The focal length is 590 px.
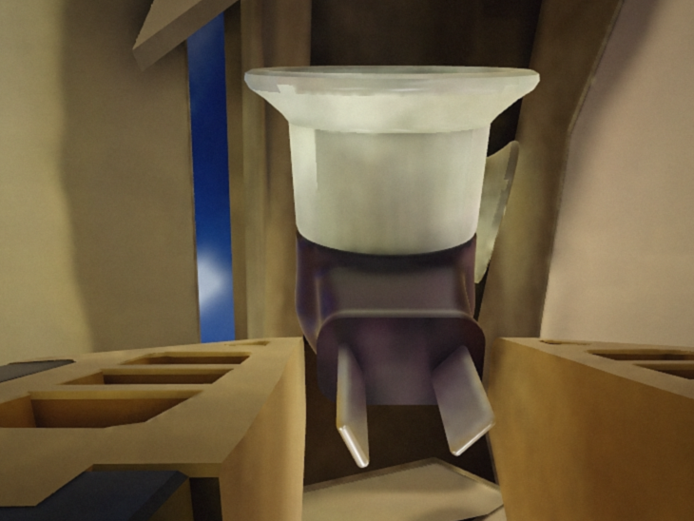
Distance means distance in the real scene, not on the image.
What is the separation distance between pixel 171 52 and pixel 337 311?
2.36 inches

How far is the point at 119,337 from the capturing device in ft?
0.456

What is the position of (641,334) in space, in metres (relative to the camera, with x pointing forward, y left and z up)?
(0.125, -0.063, -0.016)

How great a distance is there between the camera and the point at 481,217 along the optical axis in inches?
7.09

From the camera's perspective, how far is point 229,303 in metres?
0.256

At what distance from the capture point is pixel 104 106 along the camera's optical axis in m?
0.111

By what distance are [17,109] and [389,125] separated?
0.073m

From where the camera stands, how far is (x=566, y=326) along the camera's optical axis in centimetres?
12.4

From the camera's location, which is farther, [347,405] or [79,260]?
[79,260]

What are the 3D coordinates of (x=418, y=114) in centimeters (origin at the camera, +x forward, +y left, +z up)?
(8.3, -1.0, 2.1)

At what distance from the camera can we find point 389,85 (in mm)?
77

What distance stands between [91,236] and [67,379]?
0.294 feet

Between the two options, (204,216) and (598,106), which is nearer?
(598,106)

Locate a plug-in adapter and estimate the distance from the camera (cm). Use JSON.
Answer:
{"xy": [394, 160], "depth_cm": 8.8}

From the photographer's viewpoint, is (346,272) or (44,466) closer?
(44,466)

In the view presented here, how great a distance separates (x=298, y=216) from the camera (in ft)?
0.336

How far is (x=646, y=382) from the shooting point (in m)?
0.039

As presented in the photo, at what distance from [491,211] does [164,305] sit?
3.87 inches
